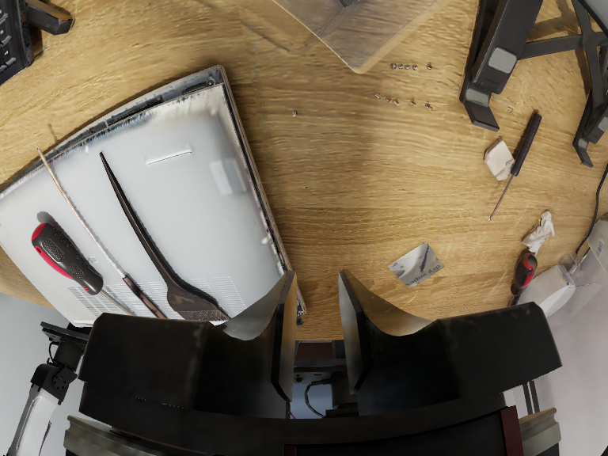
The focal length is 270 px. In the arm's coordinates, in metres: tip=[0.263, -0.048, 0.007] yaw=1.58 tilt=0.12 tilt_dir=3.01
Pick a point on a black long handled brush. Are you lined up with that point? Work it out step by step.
Black long handled brush: pixel (191, 305)
Spot straight below the gripper: (310, 188)
Error right in the picture: about -0.121 m
Error up in the picture: about -0.105 m
Picture right, in the arm's axes = (cos(yaw), sin(yaw)) = (cos(1.58), sin(1.58)) = (-0.009, 1.000)
Picture up, in the arm's axes = (-sin(yaw), cos(yaw)) = (-1.000, -0.009)
Move = error right * picture right + error up * picture up = -0.121 * (-0.009, 1.000) + (-0.105) * (-1.000, -0.009) = (0.106, -0.120) m
Goal = tip + move = (0.263, -0.048) + (0.106, -0.120) = (0.369, -0.168) m
Distance to move = sqrt(0.106^2 + (-0.120)^2) = 0.160 m
Lined up (within 0.02 m)? 0.160 >= 0.02, so no
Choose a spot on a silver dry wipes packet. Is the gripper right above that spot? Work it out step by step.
Silver dry wipes packet: pixel (424, 264)
Spot straight below the gripper: (310, 188)
Error right in the picture: about 0.113 m
Error up in the picture: about -0.089 m
Picture right, in the arm's axes = (cos(yaw), sin(yaw)) = (cos(1.58), sin(1.58)) = (-0.009, 1.000)
Picture up, in the arm's axes = (-sin(yaw), cos(yaw)) = (-1.000, -0.009)
Move = error right * picture right + error up * picture up = 0.113 * (-0.009, 1.000) + (-0.089) * (-1.000, -0.009) = (0.088, 0.114) m
Goal = tip + move = (0.263, -0.048) + (0.088, 0.114) = (0.351, 0.066) m
Distance to move = sqrt(0.088^2 + 0.114^2) = 0.144 m
Lined up (within 0.02 m)? 0.144 >= 0.02, so no
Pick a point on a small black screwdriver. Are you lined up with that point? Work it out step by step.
Small black screwdriver: pixel (526, 147)
Spot straight below the gripper: (310, 188)
Error right in the picture: about 0.175 m
Error up in the picture: about 0.046 m
Picture right, in the arm's axes = (cos(yaw), sin(yaw)) = (cos(1.58), sin(1.58)) = (-0.009, 1.000)
Picture up, in the arm's axes = (-sin(yaw), cos(yaw)) = (-1.000, -0.009)
Move = error right * picture right + error up * picture up = 0.175 * (-0.009, 1.000) + 0.046 * (-1.000, -0.009) = (-0.048, 0.175) m
Goal = tip + move = (0.263, -0.048) + (-0.048, 0.175) = (0.215, 0.127) m
Distance to move = sqrt((-0.048)^2 + 0.175^2) = 0.181 m
Lined up (within 0.02 m)? 0.181 >= 0.02, so no
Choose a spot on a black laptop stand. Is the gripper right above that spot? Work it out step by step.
Black laptop stand: pixel (512, 17)
Spot straight below the gripper: (310, 188)
Error right in the picture: about 0.118 m
Error up in the picture: about 0.138 m
Picture right, in the arm's axes = (cos(yaw), sin(yaw)) = (cos(1.58), sin(1.58)) = (-0.009, 1.000)
Picture up, in the arm's axes = (-sin(yaw), cos(yaw)) = (-1.000, -0.009)
Move = error right * picture right + error up * picture up = 0.118 * (-0.009, 1.000) + 0.138 * (-1.000, -0.009) = (-0.139, 0.117) m
Goal = tip + move = (0.263, -0.048) + (-0.139, 0.117) = (0.124, 0.069) m
Distance to move = sqrt((-0.139)^2 + 0.117^2) = 0.182 m
Lined up (within 0.02 m)? 0.182 >= 0.02, so no
